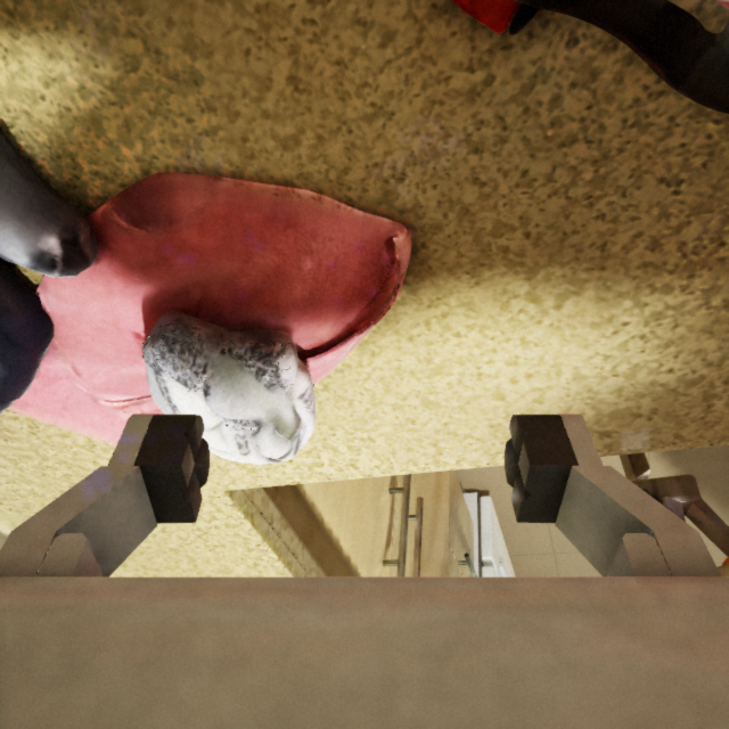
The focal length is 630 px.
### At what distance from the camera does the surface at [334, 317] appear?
12.9 inches

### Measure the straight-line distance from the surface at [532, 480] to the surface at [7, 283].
12.0 inches

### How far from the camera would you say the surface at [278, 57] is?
9.8 inches

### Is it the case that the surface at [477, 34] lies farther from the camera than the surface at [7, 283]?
no

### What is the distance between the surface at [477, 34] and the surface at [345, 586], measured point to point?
8.5 inches

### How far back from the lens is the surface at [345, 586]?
3.6 inches

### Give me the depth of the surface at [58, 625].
3.4 inches

